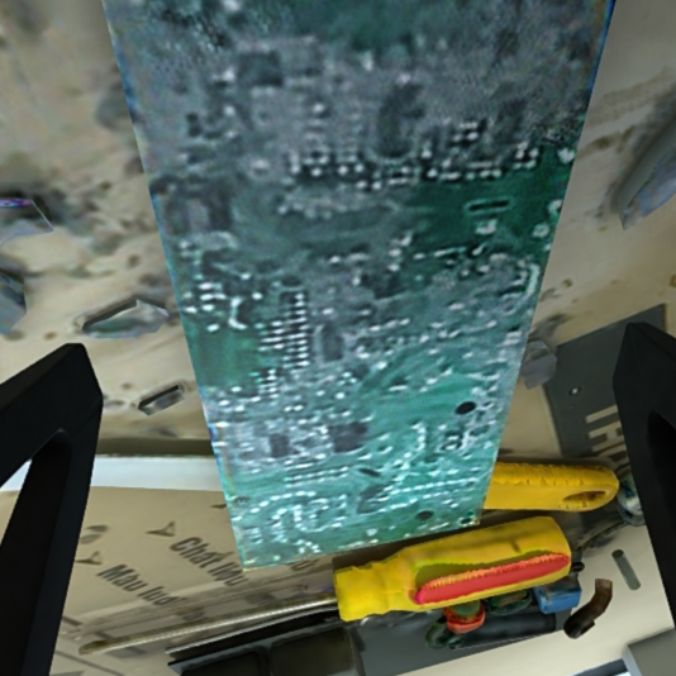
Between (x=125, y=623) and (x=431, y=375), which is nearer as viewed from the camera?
(x=431, y=375)

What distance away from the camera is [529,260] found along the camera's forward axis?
135 millimetres

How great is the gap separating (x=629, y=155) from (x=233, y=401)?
4.13 inches

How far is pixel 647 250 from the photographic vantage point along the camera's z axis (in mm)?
186

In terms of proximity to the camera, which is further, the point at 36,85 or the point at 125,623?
the point at 125,623

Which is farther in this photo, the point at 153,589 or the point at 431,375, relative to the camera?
the point at 153,589

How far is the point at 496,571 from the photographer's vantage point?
10.73 inches

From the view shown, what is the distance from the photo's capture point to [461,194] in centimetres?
12.0

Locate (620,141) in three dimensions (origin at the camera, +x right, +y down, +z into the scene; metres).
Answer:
(0.063, -0.044, 0.157)

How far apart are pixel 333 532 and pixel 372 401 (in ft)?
0.19

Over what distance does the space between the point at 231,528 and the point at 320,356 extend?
0.13 m

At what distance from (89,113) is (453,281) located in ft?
0.24

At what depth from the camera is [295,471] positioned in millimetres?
171

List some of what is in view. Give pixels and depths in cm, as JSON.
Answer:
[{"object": "yellow handled knife", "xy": [579, 485], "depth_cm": 26.0}]

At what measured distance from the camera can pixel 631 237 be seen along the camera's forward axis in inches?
7.12

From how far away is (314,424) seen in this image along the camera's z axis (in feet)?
0.52

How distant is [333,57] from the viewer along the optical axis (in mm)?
97

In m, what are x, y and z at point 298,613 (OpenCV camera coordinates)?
(-0.017, 0.117, 0.302)
